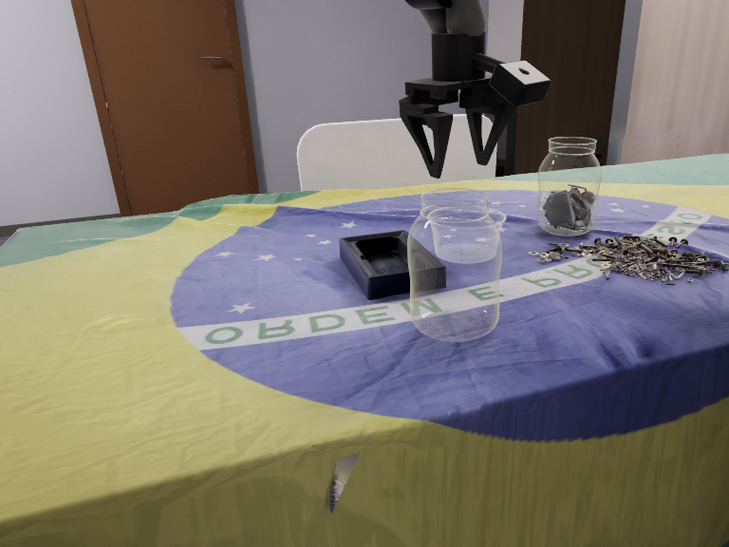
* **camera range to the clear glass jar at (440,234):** 55.5 cm.
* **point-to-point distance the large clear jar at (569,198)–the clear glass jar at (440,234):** 42.1 cm.
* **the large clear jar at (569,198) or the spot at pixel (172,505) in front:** The spot at pixel (172,505).
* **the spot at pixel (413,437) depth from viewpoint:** 48.5 cm.
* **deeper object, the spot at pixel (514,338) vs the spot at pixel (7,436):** The spot at pixel (514,338).
